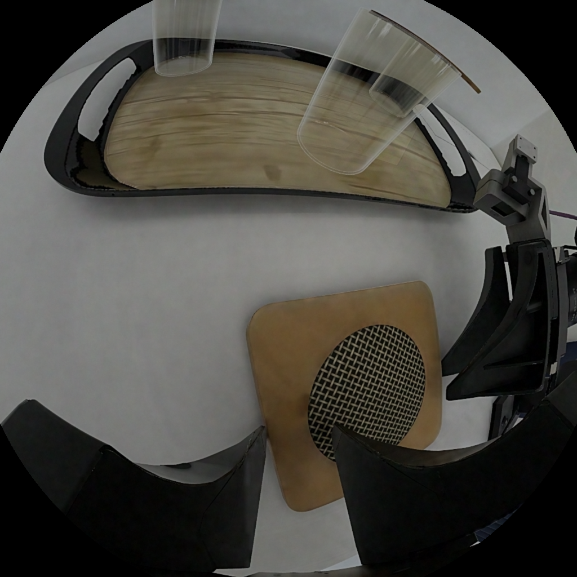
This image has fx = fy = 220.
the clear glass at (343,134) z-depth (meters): 0.11
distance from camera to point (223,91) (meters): 0.14
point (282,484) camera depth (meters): 0.10
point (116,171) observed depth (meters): 0.10
